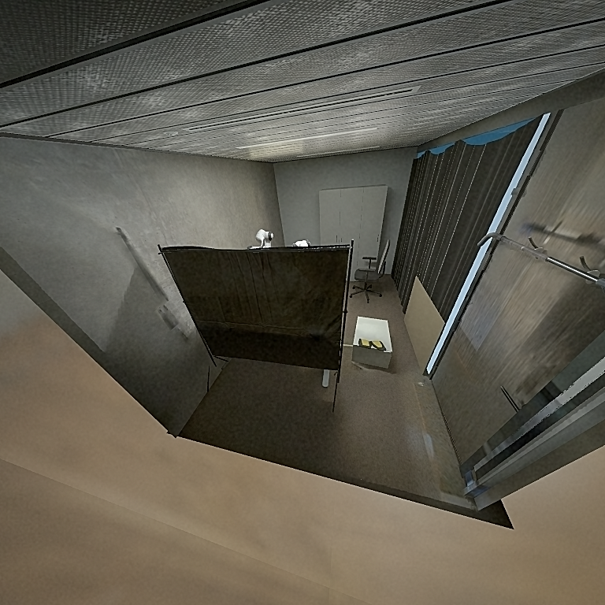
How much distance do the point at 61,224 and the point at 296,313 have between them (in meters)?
1.600

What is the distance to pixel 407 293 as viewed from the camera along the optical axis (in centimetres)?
314.1

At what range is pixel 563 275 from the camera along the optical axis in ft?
3.082

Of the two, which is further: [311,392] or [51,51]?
[311,392]

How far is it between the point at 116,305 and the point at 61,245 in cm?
46.0

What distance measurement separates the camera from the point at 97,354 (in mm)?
1316

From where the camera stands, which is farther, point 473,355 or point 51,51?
point 473,355

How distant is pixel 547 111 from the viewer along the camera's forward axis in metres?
1.048

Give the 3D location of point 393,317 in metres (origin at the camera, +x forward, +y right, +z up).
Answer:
(3.286, 1.576, -0.252)

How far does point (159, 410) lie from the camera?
69.90 inches

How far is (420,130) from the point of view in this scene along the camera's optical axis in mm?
1791

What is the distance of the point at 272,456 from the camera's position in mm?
1769

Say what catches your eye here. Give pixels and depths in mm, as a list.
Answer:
- large white box (375, 349): 2338 mm

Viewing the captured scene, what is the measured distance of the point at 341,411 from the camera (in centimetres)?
205.3

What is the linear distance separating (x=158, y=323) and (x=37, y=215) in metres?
0.971

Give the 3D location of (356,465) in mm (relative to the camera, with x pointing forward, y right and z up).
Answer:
(1669, 475, -1431)

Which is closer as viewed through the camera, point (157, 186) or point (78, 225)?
point (78, 225)

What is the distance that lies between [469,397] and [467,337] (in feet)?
1.607
